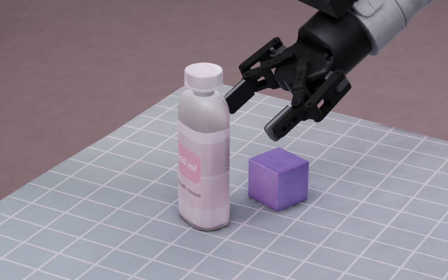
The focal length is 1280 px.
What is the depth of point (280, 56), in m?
1.447
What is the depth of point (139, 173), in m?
1.548
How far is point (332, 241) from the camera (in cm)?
140.0
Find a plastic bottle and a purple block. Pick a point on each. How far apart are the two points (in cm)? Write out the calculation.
Plastic bottle: pixel (209, 115), depth ≈ 136.0 cm
Purple block: pixel (271, 177), depth ≈ 144.9 cm
Offset in the image plane ≈ 9.7 cm
Depth offset = 144.9 - 136.0 = 8.9 cm
Total distance = √(offset in the image plane² + depth offset²) = √(9.7² + 8.9²) = 13.2 cm
